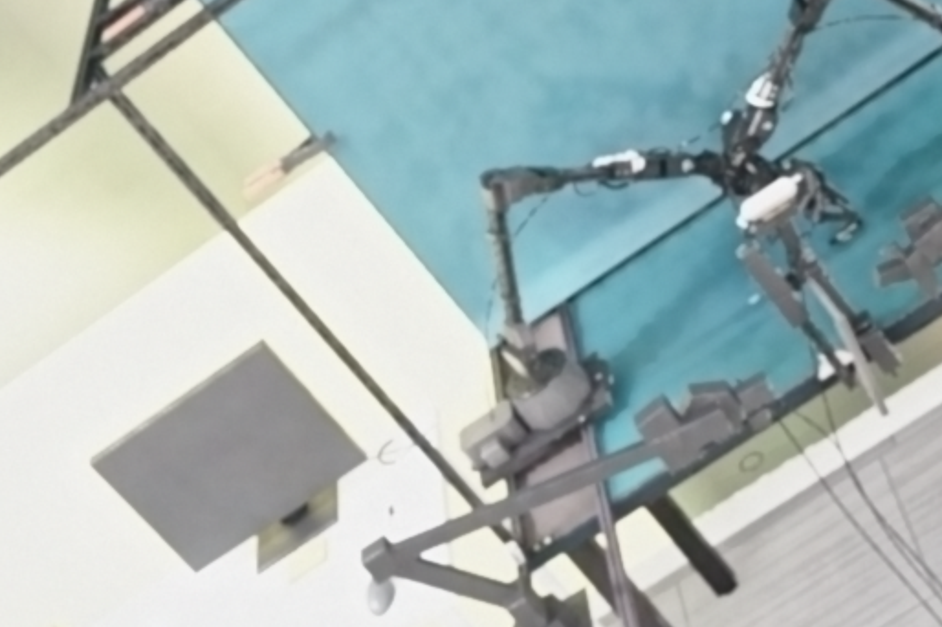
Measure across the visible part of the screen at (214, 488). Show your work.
Real span ≈ 42.7 cm
Opposite edges: (152, 532), (329, 409)
Apparent span = √((329 - 152)² + (532 - 409)²) = 216 px
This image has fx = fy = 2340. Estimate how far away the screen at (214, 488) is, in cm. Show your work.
Depth = focal length × real span / apparent span = 2340 × 42.7 / 216 = 462.6 cm
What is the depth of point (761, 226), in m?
3.57
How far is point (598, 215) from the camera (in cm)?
436.4
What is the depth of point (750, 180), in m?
3.88
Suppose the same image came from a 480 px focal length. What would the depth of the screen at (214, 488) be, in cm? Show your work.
Depth = focal length × real span / apparent span = 480 × 42.7 / 216 = 94.9 cm
